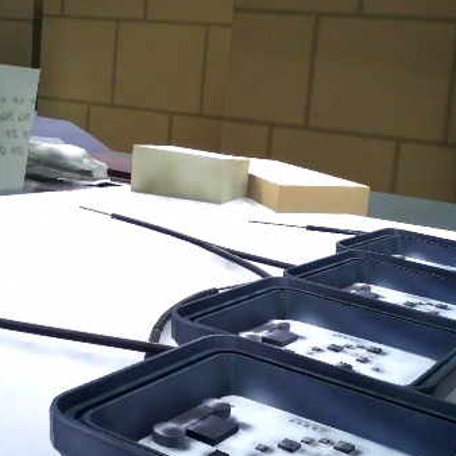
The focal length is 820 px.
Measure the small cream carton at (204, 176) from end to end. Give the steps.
True span: about 15.0 cm
Edge pixels: (132, 166), (248, 182)
Span in pixels = sqrt((248 - 132)^2 + (182 - 166)^2) = 117 px
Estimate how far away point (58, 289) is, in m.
0.541
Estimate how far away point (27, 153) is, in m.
1.029
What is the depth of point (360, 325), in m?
0.406
